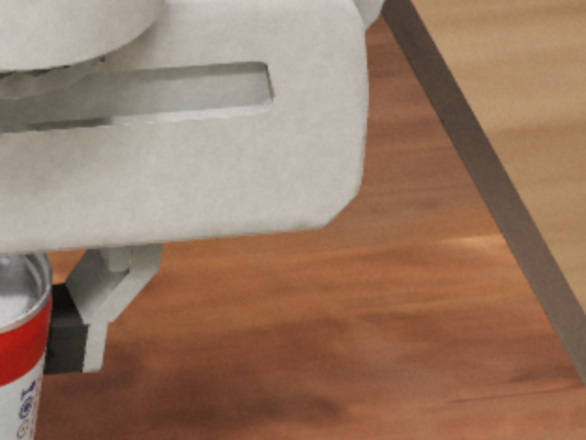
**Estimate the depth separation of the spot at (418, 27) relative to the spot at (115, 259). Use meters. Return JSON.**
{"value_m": 0.28}

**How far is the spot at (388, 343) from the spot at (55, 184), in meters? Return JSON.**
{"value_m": 0.20}

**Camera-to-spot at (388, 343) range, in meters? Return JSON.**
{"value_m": 1.36}

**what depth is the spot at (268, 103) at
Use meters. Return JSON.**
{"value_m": 1.19}

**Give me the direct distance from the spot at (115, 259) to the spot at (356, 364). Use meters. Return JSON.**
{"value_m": 0.16}

